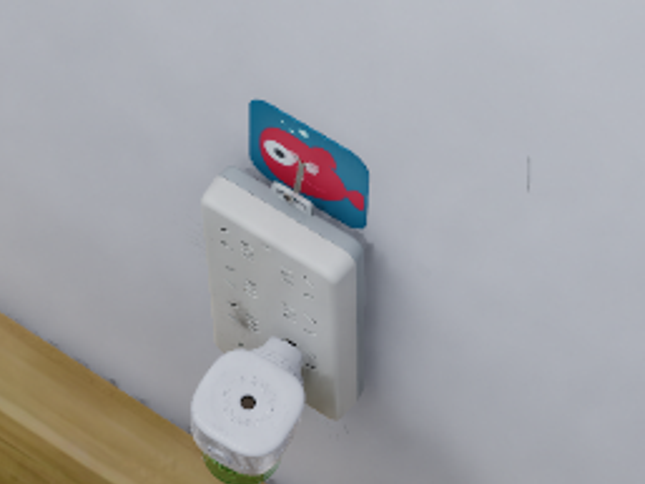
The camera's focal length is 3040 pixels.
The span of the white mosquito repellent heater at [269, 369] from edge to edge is 0.06 metres.
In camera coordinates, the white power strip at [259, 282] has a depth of 1.62 metres.
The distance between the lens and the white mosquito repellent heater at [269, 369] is 1.63 metres.
